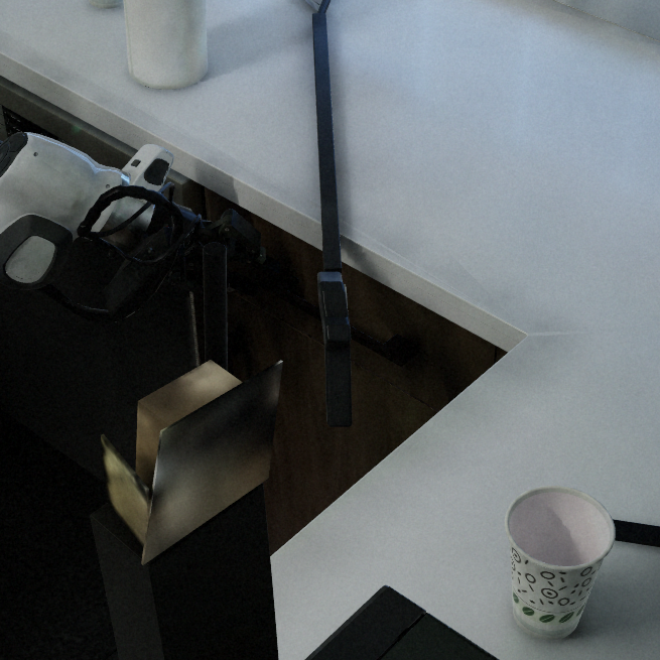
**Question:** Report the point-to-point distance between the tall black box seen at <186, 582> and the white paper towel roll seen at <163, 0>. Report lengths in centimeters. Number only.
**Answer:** 116

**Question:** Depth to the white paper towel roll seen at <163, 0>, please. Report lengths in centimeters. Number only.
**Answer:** 181

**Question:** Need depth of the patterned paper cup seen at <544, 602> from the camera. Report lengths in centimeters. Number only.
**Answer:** 121

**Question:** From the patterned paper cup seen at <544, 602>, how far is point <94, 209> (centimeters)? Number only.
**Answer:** 62

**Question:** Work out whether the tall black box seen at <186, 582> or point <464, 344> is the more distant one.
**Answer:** point <464, 344>

